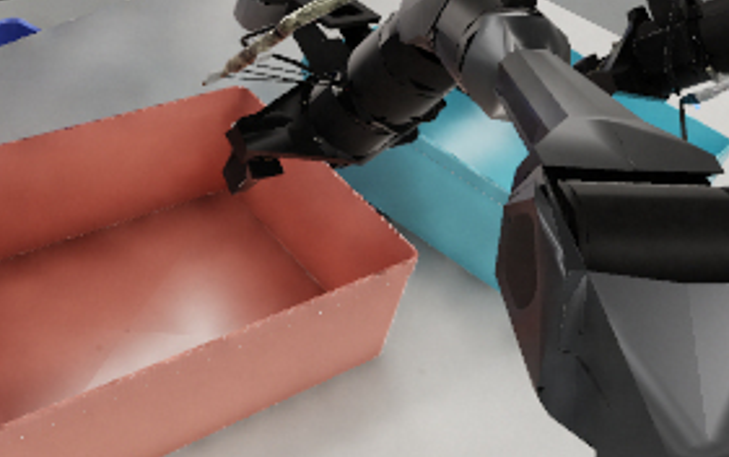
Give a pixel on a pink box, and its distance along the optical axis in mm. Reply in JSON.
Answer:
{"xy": [73, 299], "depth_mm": 894}

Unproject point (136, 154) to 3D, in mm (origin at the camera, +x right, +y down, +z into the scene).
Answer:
(-174, -58, 937)

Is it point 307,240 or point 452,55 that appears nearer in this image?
point 452,55

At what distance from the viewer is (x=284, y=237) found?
3.176ft

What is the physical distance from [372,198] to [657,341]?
25.23 inches

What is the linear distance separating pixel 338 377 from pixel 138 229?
211 mm

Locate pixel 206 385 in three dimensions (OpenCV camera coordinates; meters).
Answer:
(-0.098, 0.099, 0.773)

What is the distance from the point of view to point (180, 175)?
0.977m

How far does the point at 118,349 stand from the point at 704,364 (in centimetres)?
54.8

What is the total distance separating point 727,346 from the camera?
40.2cm

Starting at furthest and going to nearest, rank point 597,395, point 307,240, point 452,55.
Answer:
point 307,240 → point 452,55 → point 597,395

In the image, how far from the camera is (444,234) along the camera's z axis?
3.222ft

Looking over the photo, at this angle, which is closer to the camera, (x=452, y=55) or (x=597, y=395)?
(x=597, y=395)

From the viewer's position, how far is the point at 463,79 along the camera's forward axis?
1.879 ft

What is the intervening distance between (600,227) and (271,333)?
399mm

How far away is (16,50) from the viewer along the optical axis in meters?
1.131

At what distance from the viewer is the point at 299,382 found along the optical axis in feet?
2.777

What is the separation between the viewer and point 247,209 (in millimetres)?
1001
